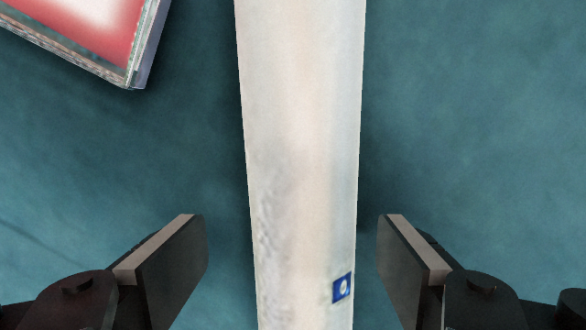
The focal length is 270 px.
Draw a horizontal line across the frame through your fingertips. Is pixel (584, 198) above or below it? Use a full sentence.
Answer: In the frame, pixel (584, 198) is above the fingertips.
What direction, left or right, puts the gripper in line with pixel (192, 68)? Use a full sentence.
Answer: To line up with pixel (192, 68), the gripper must shift left.
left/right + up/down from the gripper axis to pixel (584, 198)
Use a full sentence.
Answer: To center pixel (584, 198) on the tool axis, the gripper moves 0.119 meters to the right and 0.010 meters up.
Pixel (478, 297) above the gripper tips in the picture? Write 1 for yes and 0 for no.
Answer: 0.
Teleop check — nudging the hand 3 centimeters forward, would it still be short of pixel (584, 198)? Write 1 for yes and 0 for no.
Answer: 0
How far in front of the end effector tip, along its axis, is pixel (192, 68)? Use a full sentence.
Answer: In the gripper's forward direction, the gap from the tips to pixel (192, 68) measures 0.021 meters.
